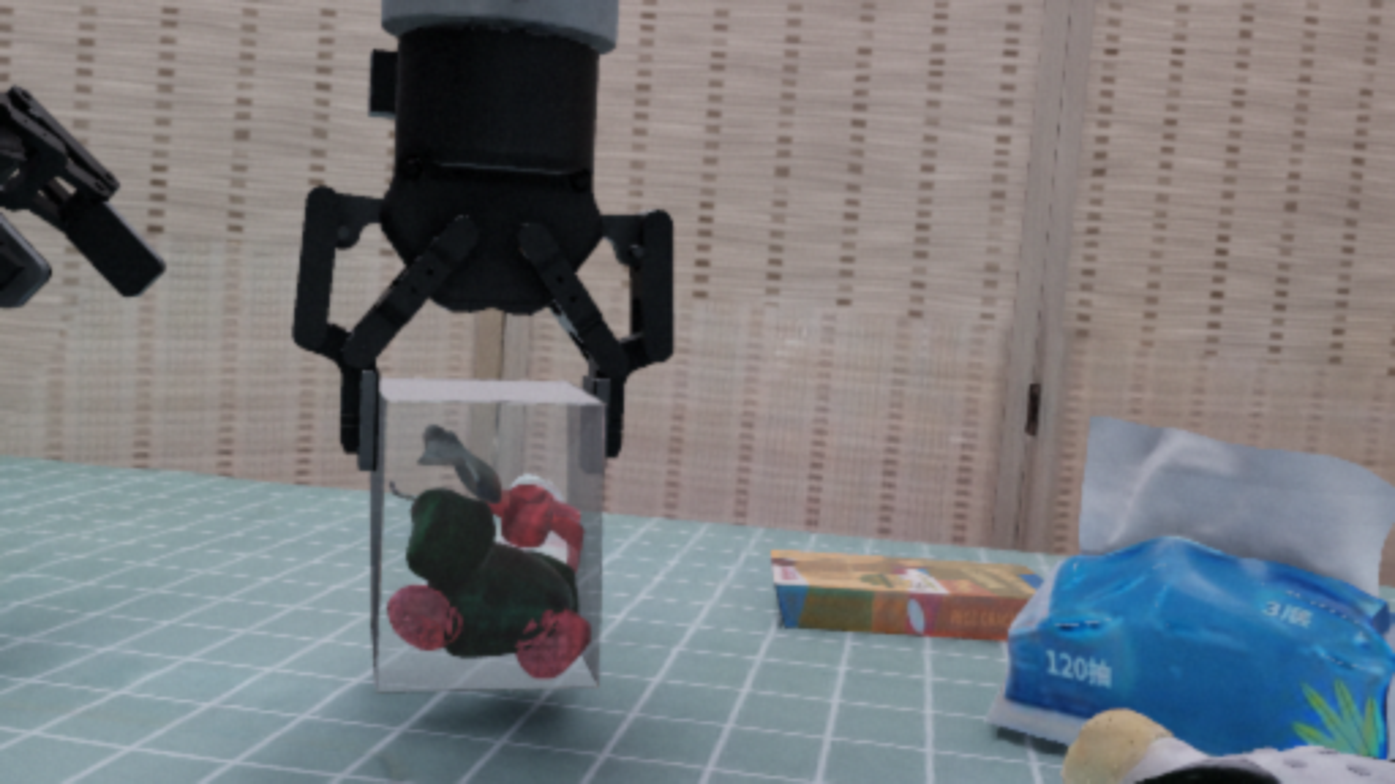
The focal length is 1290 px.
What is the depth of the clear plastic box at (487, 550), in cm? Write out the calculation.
Real span ≈ 12.1 cm
Edge pixels: (487, 379), (487, 690)
Span in pixels = 690 − 379 = 311 px
Depth = focal length × real span ÷ span in pixels = 1290 × 12.1 ÷ 311 = 50.2 cm
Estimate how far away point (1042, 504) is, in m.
1.225
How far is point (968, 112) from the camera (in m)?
1.207
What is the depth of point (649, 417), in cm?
122.4
